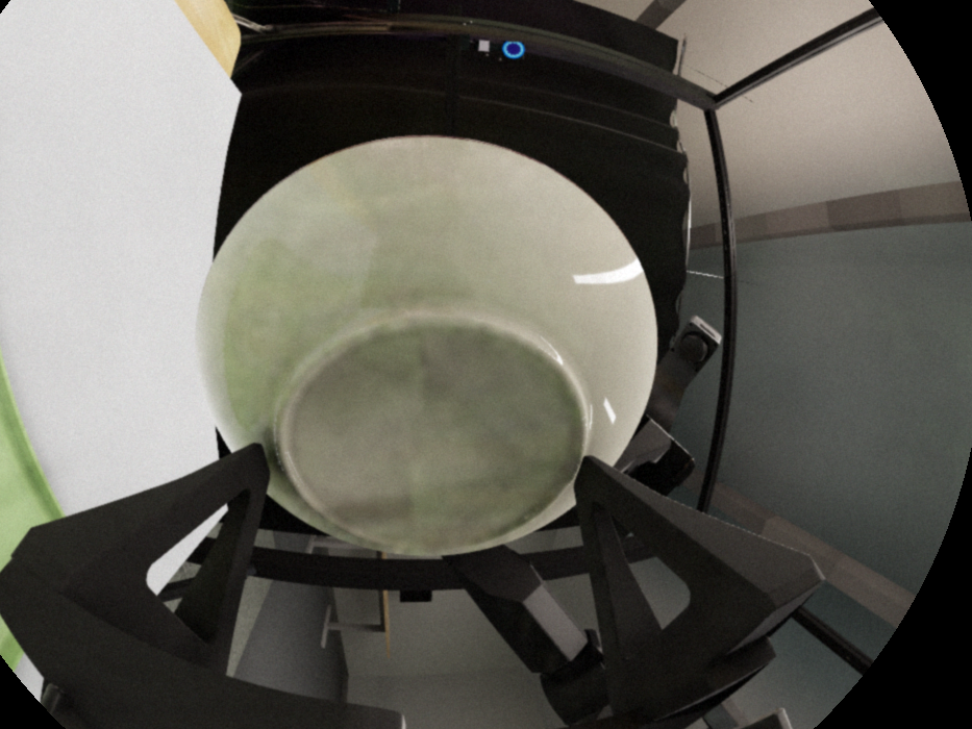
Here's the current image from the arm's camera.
**From this vantage point, how far off is pixel (429, 257) (centimeters)?**
9 cm

**Would a move to the left bring the gripper in line with pixel (154, 89)?**
yes

**In gripper-forward terms, how far away is pixel (154, 89) from the tips (centimeters)?**
17 cm

**Along the approach axis only, how far from the fingertips to pixel (165, 174) (centimeters)?**
19 cm

**How far above or below the gripper's pointing line does pixel (154, 89) sit in the in-hand camera (centimeters)?**
18 cm up

**Calculate the gripper-frame translation, excluding approach, that aligns the gripper with pixel (429, 257). I need it in centimeters.**
0 cm to the right, then 6 cm up

**vertical distance from gripper axis to pixel (165, 174) (tool frame) (centimeters)?**
11 cm up

**Left of the end effector or right of it, where's pixel (165, 174)?**
left

